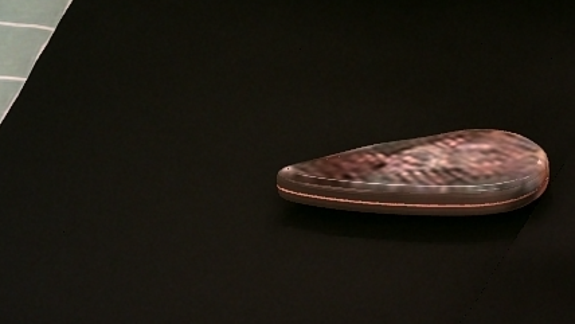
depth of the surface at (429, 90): 44.6 inches
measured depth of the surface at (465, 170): 41.6 inches
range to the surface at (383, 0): 46.8 inches
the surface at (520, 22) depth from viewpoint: 46.0 inches
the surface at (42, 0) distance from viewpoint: 47.7 inches
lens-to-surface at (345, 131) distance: 43.8 inches
